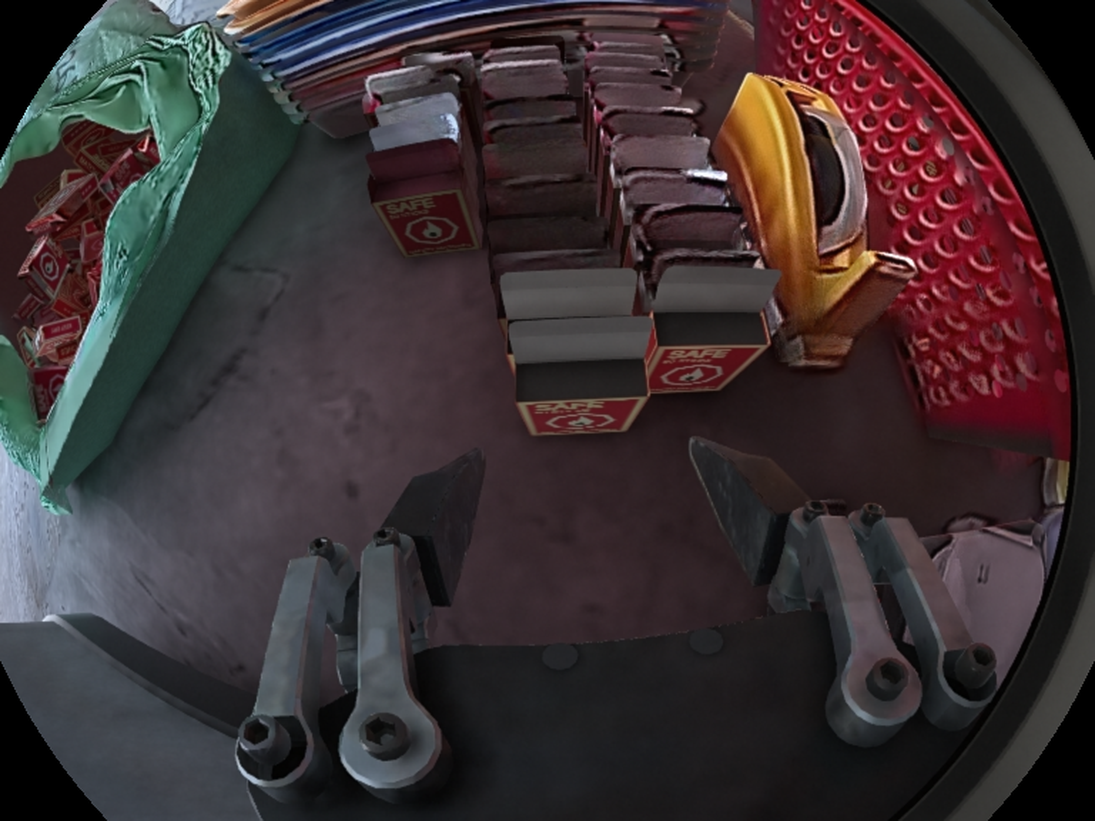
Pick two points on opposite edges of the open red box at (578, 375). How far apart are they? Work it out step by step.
True size ≈ 5.9 cm
Opposite edges: (514, 378), (647, 372)
Size in pixels = sqrt((647 - 514)^2 + (378 - 372)^2) = 133 px
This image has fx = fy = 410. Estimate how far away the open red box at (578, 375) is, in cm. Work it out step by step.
Distance = focal length * true size / size in pixels = 410 * 5.9 / 133 = 18.2 cm
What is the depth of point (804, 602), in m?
0.068
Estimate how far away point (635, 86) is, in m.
0.212
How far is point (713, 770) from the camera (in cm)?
2.9
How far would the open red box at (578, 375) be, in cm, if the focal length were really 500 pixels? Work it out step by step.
Distance = focal length * true size / size in pixels = 500 * 5.9 / 133 = 22.2 cm
